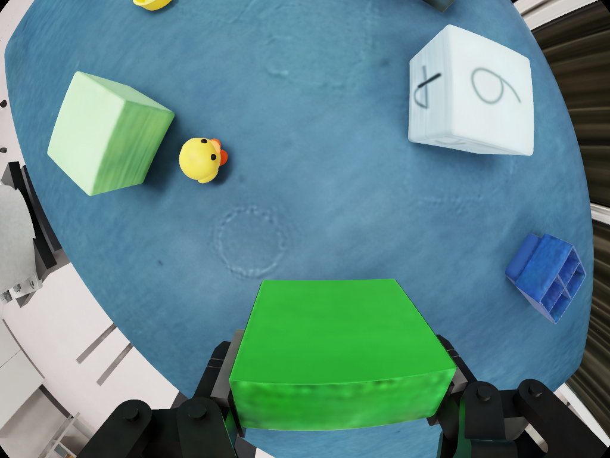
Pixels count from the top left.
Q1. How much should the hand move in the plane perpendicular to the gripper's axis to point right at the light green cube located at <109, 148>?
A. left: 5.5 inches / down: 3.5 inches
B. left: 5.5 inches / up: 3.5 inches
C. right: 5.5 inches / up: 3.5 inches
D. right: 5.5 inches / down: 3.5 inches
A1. B

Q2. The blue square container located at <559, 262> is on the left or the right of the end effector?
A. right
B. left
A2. A

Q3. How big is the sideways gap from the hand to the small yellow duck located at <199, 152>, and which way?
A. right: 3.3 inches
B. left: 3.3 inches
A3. B

